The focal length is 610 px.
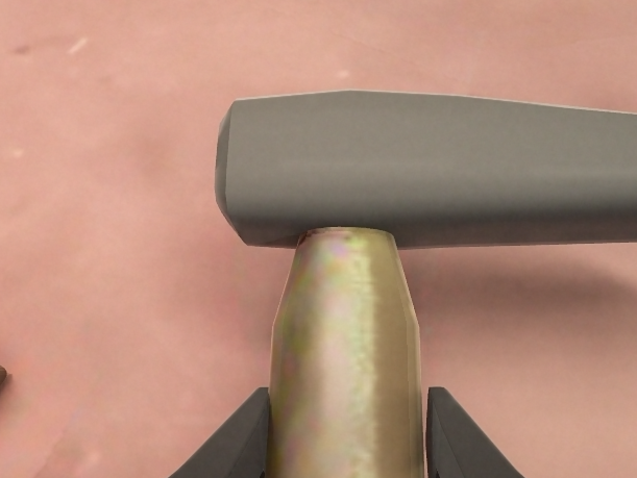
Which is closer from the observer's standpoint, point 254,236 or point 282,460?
point 282,460

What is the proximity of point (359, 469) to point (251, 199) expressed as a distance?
0.048 m

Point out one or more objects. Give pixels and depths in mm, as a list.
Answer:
- large hammer (340, 379): 99 mm

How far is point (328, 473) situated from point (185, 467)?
0.95 inches

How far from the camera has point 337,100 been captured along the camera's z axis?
0.111m

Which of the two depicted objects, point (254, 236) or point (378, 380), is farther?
point (254, 236)

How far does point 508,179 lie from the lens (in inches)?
4.10

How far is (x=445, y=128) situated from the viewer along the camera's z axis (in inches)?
4.24

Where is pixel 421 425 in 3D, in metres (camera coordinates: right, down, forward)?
(0.018, 0.032, 0.104)

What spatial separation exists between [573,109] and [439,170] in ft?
0.092

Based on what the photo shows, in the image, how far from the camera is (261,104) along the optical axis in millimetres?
112

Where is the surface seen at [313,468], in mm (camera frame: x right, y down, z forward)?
(-1, 36, 95)

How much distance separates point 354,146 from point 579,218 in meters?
0.043

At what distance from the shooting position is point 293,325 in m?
0.104

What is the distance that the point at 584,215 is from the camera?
0.107 meters

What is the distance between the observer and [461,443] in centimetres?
8.6

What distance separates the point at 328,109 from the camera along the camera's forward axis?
0.360ft
